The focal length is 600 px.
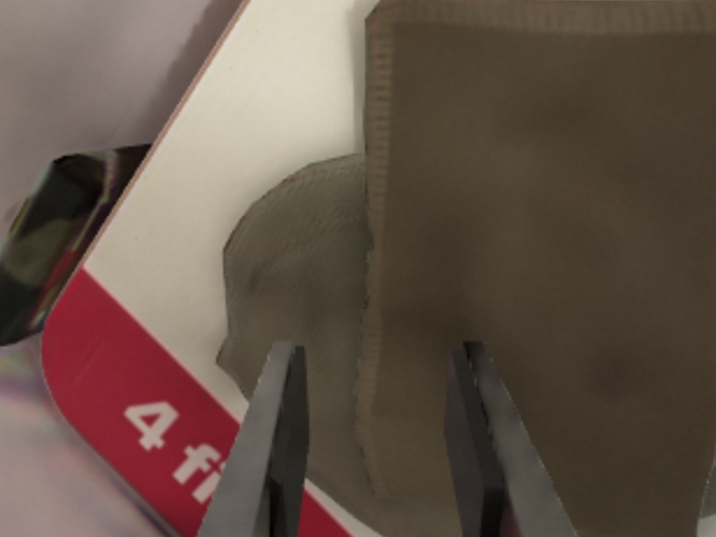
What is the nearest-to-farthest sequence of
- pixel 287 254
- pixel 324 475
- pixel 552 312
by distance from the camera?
1. pixel 552 312
2. pixel 287 254
3. pixel 324 475

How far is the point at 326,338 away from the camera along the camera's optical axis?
18.8 cm

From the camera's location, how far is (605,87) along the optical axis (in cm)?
13.6

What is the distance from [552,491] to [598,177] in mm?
84

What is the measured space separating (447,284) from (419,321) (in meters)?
0.01

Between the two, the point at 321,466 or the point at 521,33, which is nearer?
the point at 521,33

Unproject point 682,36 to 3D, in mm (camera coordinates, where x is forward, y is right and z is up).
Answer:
(129, 69, 49)

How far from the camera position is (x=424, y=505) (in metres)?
0.19

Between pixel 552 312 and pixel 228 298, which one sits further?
pixel 228 298

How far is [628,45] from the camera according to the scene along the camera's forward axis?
0.13 meters

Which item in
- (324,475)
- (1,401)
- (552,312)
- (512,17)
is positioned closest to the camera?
(512,17)

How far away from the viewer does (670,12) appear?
128mm

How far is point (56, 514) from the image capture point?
0.23 metres

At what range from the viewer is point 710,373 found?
14.7 centimetres

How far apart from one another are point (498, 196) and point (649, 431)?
0.08m

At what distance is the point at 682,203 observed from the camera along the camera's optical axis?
0.450 feet

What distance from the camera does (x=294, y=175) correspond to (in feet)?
0.58

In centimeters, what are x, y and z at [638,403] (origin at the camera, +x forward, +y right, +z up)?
(15.8, 7.5, -3.6)

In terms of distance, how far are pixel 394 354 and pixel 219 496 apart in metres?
0.10

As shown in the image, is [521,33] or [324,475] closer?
[521,33]

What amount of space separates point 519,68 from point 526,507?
0.10m

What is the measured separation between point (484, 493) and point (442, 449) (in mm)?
98

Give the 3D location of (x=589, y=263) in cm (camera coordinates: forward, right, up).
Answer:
(14.9, 5.8, 0.1)
